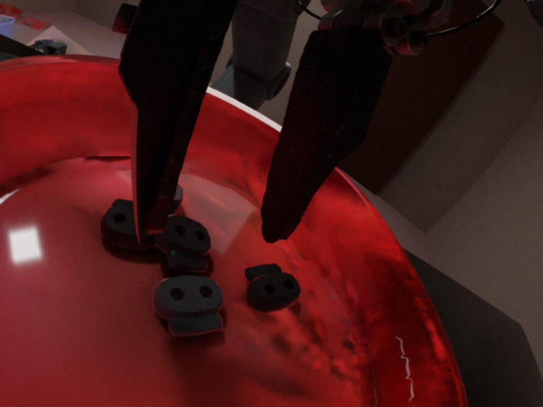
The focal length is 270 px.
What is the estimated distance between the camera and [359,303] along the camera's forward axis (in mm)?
111

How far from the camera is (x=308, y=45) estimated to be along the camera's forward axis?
6.3 centimetres

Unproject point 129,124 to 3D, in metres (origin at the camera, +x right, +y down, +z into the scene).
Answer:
(-0.068, -0.038, 0.111)

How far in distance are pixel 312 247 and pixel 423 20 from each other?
0.11 meters

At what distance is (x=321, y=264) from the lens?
12.4cm

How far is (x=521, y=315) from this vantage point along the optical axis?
892mm

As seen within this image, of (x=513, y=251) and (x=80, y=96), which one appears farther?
(x=513, y=251)

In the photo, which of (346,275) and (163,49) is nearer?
(163,49)

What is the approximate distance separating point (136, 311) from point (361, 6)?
12.0 cm

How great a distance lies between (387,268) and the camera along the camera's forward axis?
0.376ft

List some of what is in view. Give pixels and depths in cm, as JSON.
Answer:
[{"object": "cord lock", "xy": [187, 304], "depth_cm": 6.8}]

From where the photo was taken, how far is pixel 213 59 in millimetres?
36

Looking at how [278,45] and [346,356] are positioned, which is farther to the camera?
[278,45]

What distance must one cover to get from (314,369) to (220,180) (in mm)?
97

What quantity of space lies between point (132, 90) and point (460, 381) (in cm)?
13.6

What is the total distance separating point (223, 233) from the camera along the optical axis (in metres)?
0.11

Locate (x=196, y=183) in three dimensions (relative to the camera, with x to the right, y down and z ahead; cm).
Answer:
(-3.5, -0.9, 12.2)

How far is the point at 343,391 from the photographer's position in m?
0.08
